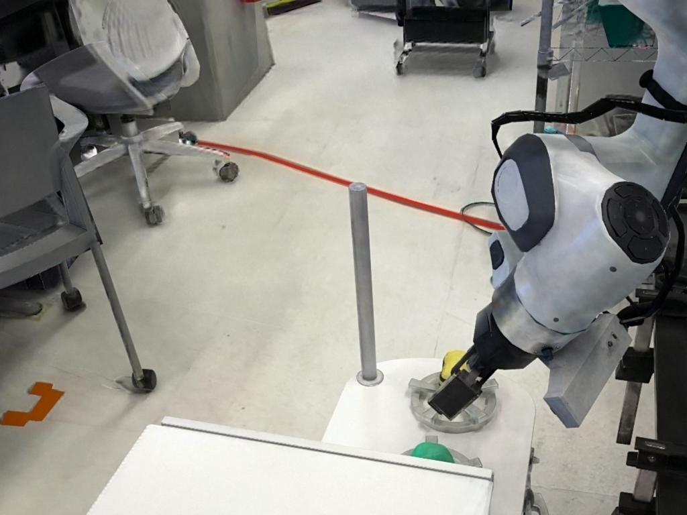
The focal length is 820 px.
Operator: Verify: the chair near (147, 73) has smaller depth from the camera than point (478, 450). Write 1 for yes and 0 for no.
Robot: 0
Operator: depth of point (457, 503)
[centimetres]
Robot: 62.5 cm.
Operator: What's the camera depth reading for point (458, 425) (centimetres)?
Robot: 120.9 cm.
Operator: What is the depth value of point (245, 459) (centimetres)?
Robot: 67.7 cm.
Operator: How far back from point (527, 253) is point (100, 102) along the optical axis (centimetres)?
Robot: 181.6 cm.
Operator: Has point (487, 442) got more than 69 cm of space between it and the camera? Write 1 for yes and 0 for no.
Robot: 1
